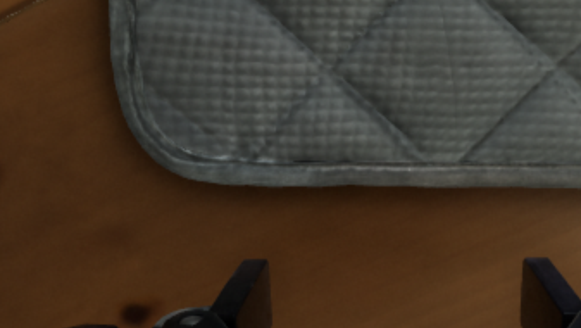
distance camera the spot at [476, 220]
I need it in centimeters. 19.8 centimeters
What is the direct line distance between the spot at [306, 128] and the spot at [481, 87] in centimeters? 6.2 centimeters
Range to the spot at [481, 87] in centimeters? 18.3 centimeters
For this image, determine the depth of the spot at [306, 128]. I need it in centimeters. 19.6 centimeters
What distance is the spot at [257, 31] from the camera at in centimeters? 19.6 centimeters
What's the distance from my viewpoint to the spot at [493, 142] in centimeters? 18.5 centimeters
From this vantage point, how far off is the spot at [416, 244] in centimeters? 20.4 centimeters
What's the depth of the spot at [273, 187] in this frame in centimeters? 21.1 centimeters
